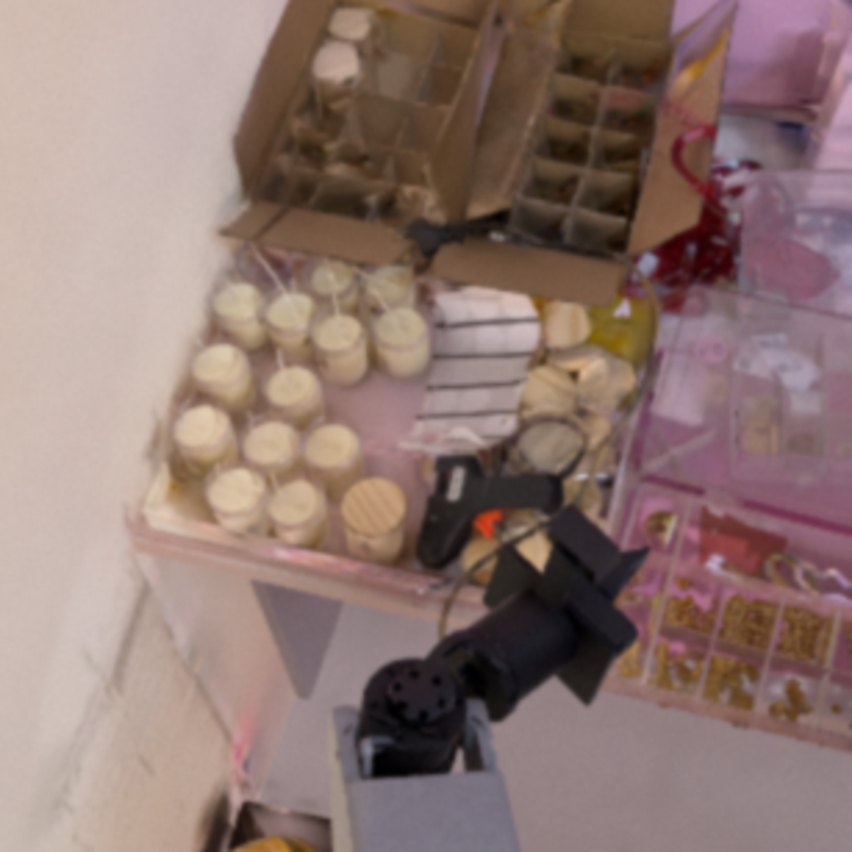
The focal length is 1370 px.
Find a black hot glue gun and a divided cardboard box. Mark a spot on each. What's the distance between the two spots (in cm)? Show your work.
Black hot glue gun: at (462, 509), depth ≈ 116.3 cm
Divided cardboard box: at (409, 167), depth ≈ 131.8 cm
Difference across the image ≈ 32.8 cm
Depth difference = 131.8 − 116.3 = 15.5 cm
Straight-line distance = √(difference across the image² + depth difference²) = √(32.8² + 15.5²) = 36.3 cm
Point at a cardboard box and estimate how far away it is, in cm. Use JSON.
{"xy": [570, 129], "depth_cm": 134.1}
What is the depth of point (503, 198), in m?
1.214
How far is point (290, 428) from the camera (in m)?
1.179
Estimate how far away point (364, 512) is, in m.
1.126
